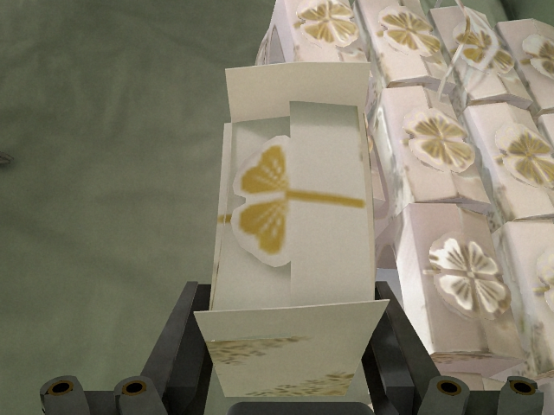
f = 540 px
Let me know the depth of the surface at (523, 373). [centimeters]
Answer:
30.6 cm
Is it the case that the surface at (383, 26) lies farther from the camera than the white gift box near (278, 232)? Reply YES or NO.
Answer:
YES
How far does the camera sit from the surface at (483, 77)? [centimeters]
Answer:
38.1 cm
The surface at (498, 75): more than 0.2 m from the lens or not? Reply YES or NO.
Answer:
YES
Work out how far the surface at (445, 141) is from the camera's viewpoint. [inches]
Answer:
13.4 in
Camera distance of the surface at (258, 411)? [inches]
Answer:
3.2 in
